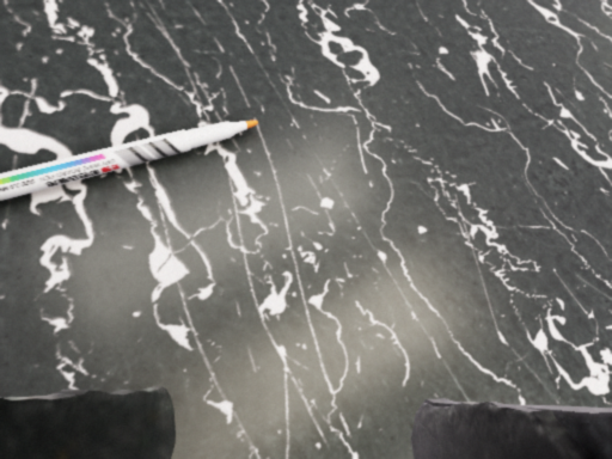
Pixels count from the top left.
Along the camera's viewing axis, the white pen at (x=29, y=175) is 8.0 in out.
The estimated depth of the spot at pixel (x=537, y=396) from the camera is 8.6 in.
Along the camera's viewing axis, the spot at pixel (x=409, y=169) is 10.1 in out.
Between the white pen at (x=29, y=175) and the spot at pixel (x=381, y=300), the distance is 6.2 in.
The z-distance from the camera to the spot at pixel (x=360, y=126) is 10.4 in.
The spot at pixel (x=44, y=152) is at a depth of 8.6 in.
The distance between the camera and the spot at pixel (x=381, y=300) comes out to 8.7 in.
